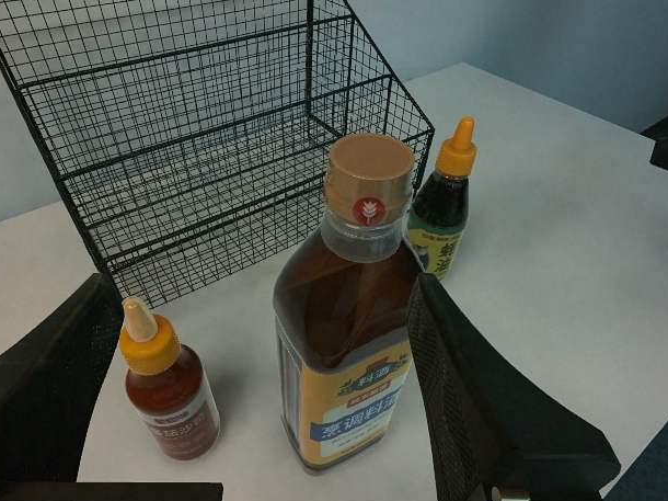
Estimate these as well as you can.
Input: Relative to where the hand is now, is the red-brown seasoning bottle at column 183, row 409 left or right? Answer in a sentence.
Output: Horizontally, the red-brown seasoning bottle at column 183, row 409 is offset from the gripper to the left.
Input: Fingertips to the large brown seasoning bottle at column 364, row 328: how far? Roughly is fine. Answer in a sentence.
Output: The distance separating the large brown seasoning bottle at column 364, row 328 from the fingertips is 6 cm.
Input: Relative to the hand, does the black wire rack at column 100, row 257 fall on the left or right? Answer in a sentence.
Output: In this image, the black wire rack sits on the gripper's left.
Input: Current distance from fingertips to point column 638, row 444? Roughly is fine. Answer in a sentence.
Output: The distance separating point column 638, row 444 from the fingertips is 37 cm.
Input: How far does point column 323, row 173 sit to either side of the jaws? Roughly is fine. Answer in a sentence.
Output: Measured left/right from the fingertips, point column 323, row 173 sits 3 cm to the right.
Input: Does the TCP fall short of the red-brown seasoning bottle at column 183, row 409 after 2 cm along its heading?
Output: yes
